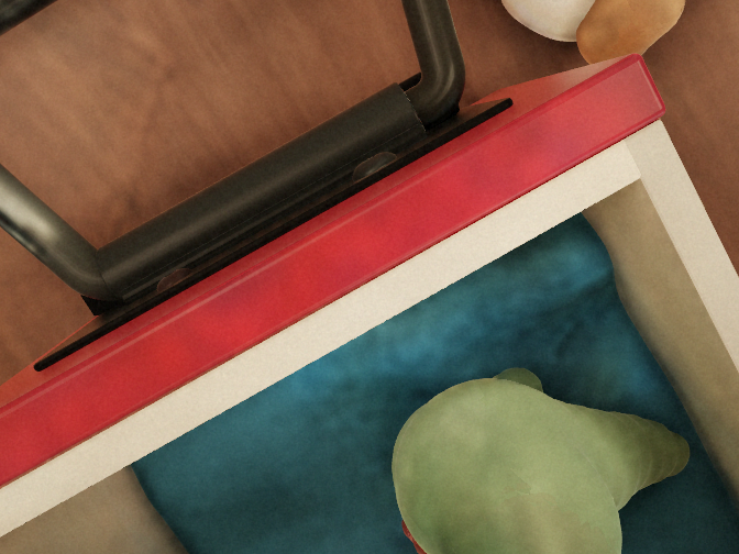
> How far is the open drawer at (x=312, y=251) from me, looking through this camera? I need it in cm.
9.1 centimetres
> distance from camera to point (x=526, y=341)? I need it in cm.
14.2 centimetres
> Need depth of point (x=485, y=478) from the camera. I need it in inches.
3.8 inches
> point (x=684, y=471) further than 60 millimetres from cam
yes
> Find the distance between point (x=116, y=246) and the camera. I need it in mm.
129 millimetres
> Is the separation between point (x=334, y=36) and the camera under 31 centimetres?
yes
